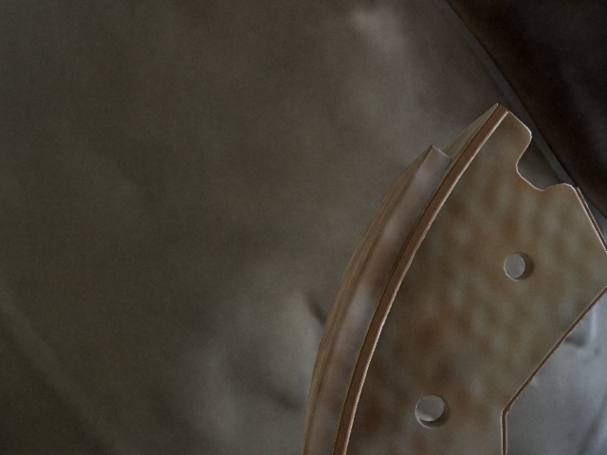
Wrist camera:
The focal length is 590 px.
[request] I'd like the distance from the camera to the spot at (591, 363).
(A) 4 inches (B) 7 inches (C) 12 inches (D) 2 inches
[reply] (B) 7 inches
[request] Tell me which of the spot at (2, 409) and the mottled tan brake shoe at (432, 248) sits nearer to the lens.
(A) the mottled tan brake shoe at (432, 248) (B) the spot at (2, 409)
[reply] (A) the mottled tan brake shoe at (432, 248)
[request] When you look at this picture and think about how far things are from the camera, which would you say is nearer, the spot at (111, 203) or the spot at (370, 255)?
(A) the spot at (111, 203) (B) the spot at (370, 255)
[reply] (B) the spot at (370, 255)
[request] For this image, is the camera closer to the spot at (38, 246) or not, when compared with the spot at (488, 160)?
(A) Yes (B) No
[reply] (B) No
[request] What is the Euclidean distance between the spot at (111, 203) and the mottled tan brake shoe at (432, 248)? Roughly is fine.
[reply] 3 inches.
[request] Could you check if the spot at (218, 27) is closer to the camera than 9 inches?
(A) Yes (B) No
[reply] (A) Yes
